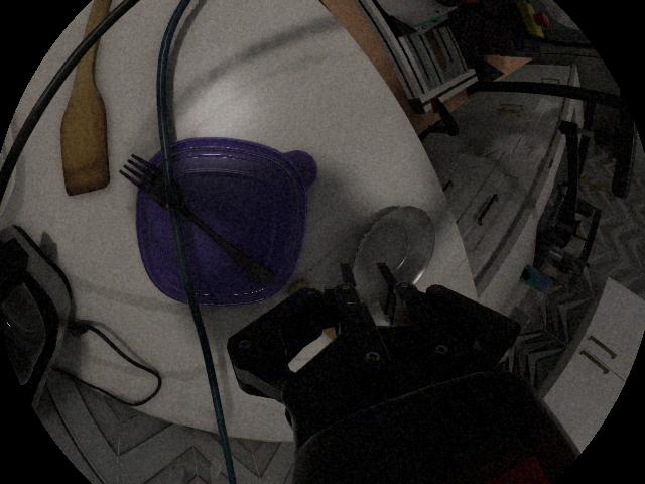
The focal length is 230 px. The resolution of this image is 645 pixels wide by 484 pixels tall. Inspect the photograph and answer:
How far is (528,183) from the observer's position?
57.3cm

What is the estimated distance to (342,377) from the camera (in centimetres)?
6.6

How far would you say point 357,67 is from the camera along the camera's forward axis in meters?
0.19

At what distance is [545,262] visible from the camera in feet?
2.76

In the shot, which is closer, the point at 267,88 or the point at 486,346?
the point at 486,346

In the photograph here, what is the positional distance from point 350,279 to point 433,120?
0.53 m

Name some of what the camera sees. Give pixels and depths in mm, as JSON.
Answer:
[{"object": "wooden spatula", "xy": [85, 139], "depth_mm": 112}, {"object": "drawer", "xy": [510, 179], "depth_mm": 646}, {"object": "purple lid", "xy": [230, 179], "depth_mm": 192}]

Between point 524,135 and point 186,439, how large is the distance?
5.001 ft

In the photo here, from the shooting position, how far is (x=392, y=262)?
0.31 metres

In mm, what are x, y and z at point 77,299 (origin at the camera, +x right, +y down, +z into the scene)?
(-294, 70, 156)

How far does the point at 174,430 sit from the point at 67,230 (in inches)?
15.66

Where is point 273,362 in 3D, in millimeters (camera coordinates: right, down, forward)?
(-17, 42, 71)

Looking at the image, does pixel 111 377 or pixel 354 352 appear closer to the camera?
pixel 354 352

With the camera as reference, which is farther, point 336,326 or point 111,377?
point 111,377

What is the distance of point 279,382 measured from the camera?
0.226 ft

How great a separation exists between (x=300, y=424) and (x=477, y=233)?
799mm

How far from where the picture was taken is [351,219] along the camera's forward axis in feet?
0.85

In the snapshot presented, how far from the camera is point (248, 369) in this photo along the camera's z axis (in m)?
0.07
